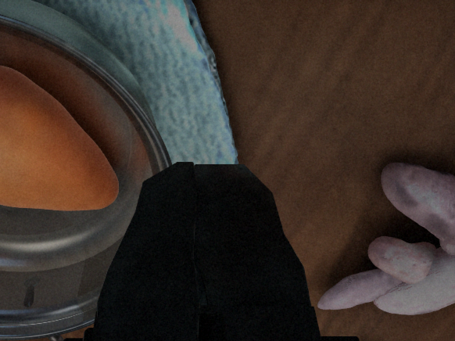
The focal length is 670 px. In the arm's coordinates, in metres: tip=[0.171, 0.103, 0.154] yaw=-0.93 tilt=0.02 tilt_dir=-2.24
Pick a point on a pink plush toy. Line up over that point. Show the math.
Pink plush toy: pixel (424, 267)
Spot straight below the gripper: (195, 62)
Error right in the image ≈ 0.073 m
Error up in the image ≈ -0.067 m
Image right, in the arm's axes = (cos(yaw), sin(yaw)) = (cos(-0.93), sin(-0.93)) = (0.598, -0.802)
Image up, in the arm's axes = (-sin(yaw), cos(yaw)) = (0.802, 0.598)
Move = error right * image right + error up * image up = 0.073 * (0.598, -0.802) + (-0.067) * (0.802, 0.598) = (-0.010, -0.099) m
Goal = tip + move = (0.171, 0.103) + (-0.010, -0.099) = (0.161, 0.004) m
Distance to move = sqrt((-0.010)^2 + (-0.099)^2) = 0.100 m
Lined up already (within 0.02 m)? 0.100 >= 0.02, so no
